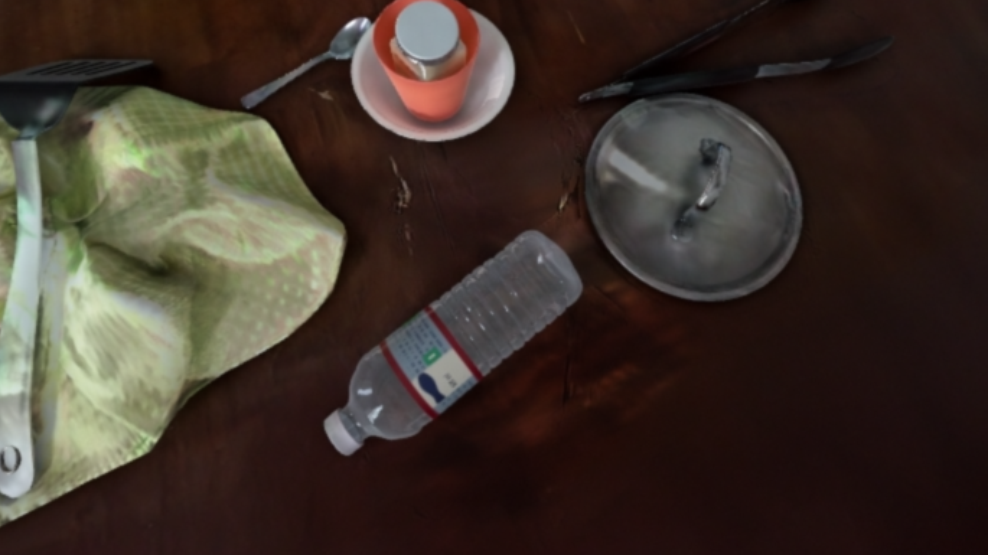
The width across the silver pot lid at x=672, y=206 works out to 7.6 in.
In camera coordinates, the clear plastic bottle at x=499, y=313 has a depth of 12.3 in.
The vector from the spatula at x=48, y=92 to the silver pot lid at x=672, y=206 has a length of 19.0 in.
